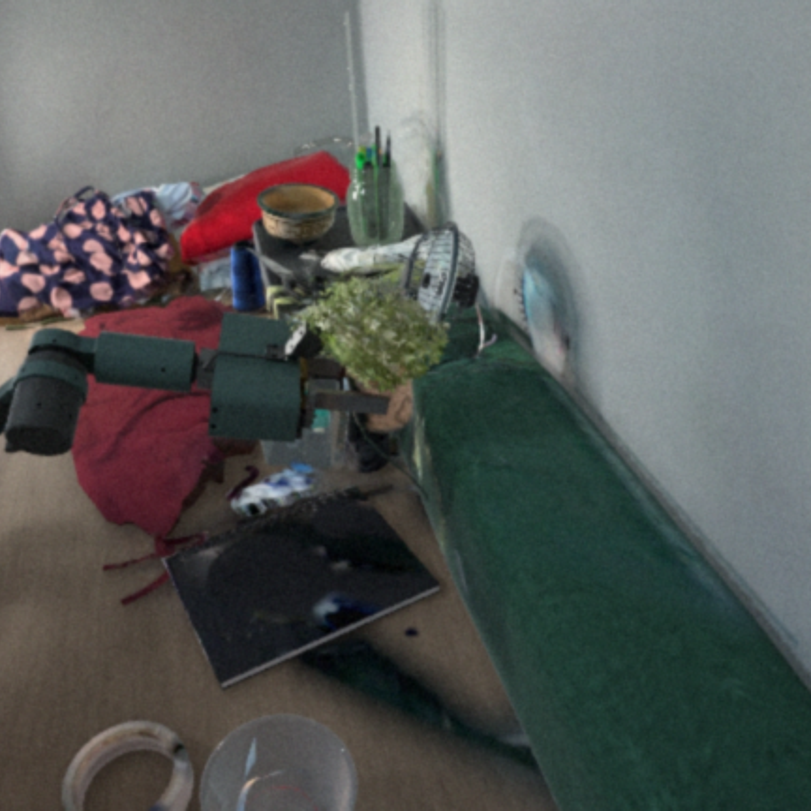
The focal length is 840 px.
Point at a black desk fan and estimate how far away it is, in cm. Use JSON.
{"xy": [442, 265], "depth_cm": 89.2}
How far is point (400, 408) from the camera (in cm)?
76.4
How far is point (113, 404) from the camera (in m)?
1.112
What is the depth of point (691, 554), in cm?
63.9
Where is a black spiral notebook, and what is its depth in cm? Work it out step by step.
Location: (290, 556)
Edge pixels: (191, 624), (396, 531)
Apparent size = sqrt((396 - 191)**2 + (624 - 531)**2) = 225 px
True size ~ 23.4 cm
Depth = focal length * true size / apparent size = 840 * 23.4 / 225 = 87.4 cm
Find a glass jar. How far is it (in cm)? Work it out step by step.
Location: (367, 209)
Edge pixels: (347, 203), (403, 203)
Apparent size = 403 - 347 = 56 px
True size ~ 8.1 cm
Depth = focal length * true size / apparent size = 840 * 8.1 / 56 = 121.5 cm
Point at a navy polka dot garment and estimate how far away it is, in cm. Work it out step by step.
Location: (100, 254)
Edge pixels: (73, 317), (75, 193)
Apparent size = sqrt((75 - 73)**2 + (317 - 193)**2) = 124 px
True size ~ 22.3 cm
Depth = focal length * true size / apparent size = 840 * 22.3 / 124 = 151.1 cm
